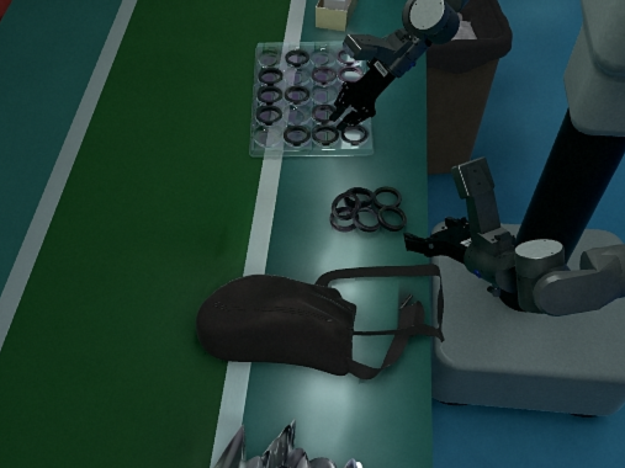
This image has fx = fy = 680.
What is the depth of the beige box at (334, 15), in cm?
170.9
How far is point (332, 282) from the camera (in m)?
1.243
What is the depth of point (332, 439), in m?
1.072
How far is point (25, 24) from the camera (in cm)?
174.6
